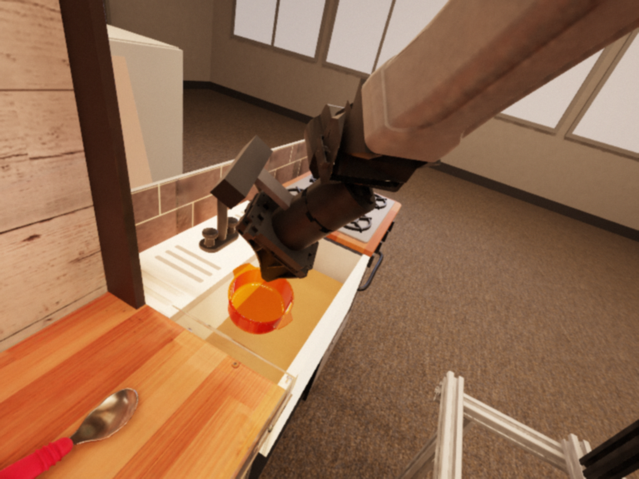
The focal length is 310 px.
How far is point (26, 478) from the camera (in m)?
0.208
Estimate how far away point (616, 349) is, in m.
1.419
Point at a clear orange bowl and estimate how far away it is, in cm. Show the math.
Pixel: (262, 309)
Endpoints: (227, 298), (294, 298)
Size in pixels = 294 − 227 = 67 px
Physical size ≈ 8.5 cm
Depth = focal length × physical size ÷ size in pixels = 310 × 8.5 ÷ 67 = 39.3 cm
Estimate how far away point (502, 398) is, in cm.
103.0
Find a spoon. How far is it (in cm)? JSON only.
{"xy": [35, 466], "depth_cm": 21.3}
